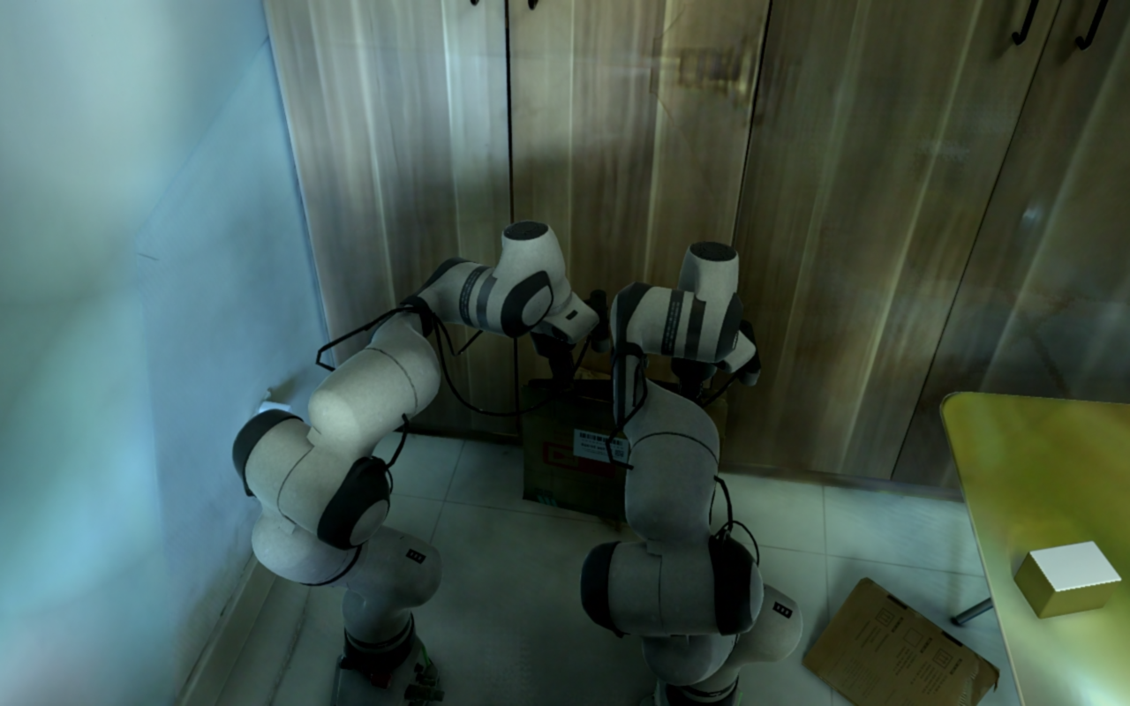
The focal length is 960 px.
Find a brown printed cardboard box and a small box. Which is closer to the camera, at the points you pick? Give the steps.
Brown printed cardboard box: at (883, 649), depth ≈ 173.8 cm
Small box: at (1082, 566), depth ≈ 129.8 cm
Compare the depths: 129.8 < 173.8
Answer: small box
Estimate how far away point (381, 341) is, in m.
1.260
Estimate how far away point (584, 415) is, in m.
1.656
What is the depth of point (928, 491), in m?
2.074
